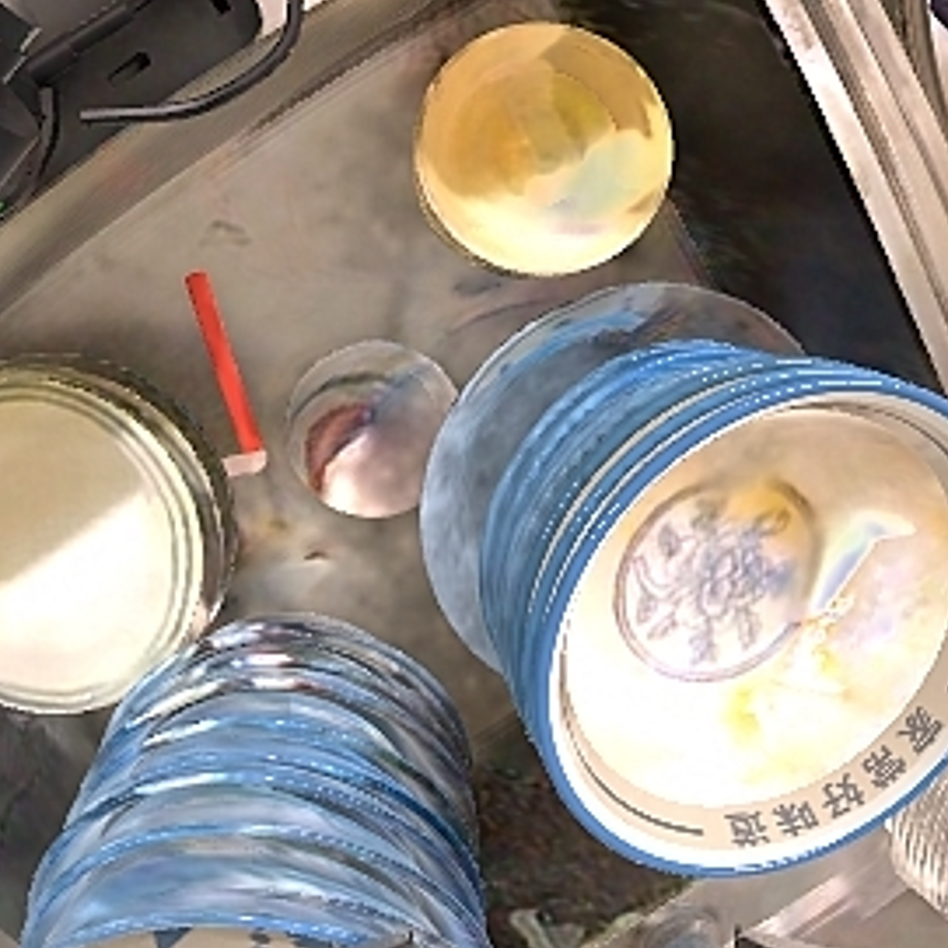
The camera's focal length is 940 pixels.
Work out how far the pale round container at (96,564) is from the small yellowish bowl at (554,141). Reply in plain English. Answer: Straight-line distance, the pale round container at (96,564) to the small yellowish bowl at (554,141): 0.320 m.
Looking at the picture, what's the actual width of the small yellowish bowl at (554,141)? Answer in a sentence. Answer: The small yellowish bowl at (554,141) measures 0.113 m across.
